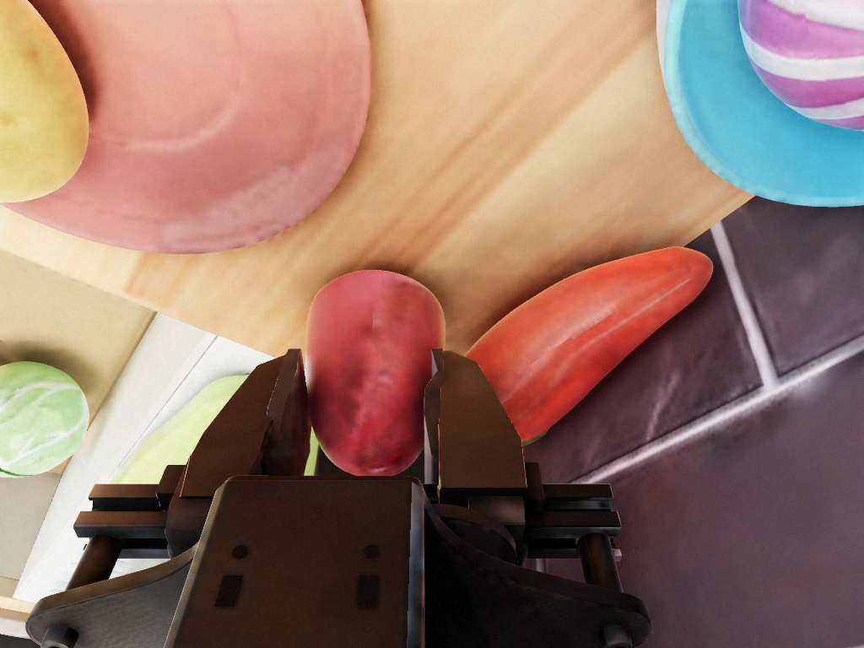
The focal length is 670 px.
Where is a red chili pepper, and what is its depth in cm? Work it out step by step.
Location: (558, 366)
Edge pixels: (554, 284), (622, 359)
Size in the image = √((622 - 554)² + (359 - 284)²) = 101 px
Real size ≈ 2.5 cm
Distance = focal length · real size / size in the image = 670 · 2.5 / 101 = 16.6 cm
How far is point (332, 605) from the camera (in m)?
0.076
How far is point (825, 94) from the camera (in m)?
0.094
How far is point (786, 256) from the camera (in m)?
0.139
